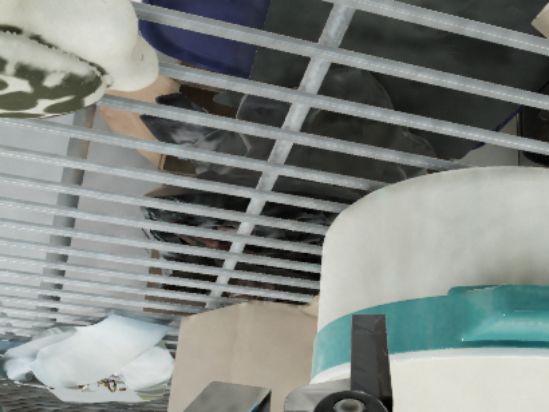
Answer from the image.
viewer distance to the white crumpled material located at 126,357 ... 15.7 in
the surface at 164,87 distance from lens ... 35.5 in
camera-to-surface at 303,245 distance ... 11.4 in
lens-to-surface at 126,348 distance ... 15.6 in
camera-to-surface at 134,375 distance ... 18.3 in
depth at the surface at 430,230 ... 8.2 in
